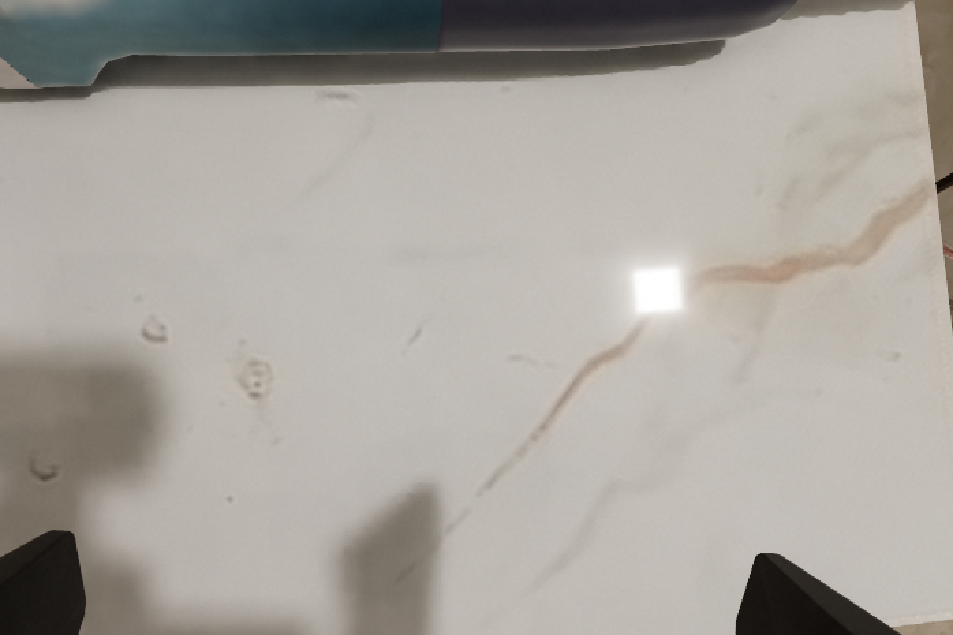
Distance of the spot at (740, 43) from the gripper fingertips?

19.4 centimetres

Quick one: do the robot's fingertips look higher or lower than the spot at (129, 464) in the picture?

lower

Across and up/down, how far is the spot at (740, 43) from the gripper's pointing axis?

right by 8.9 centimetres; up by 4.4 centimetres

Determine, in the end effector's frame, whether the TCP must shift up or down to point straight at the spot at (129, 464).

down

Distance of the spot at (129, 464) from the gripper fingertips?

14.8 centimetres

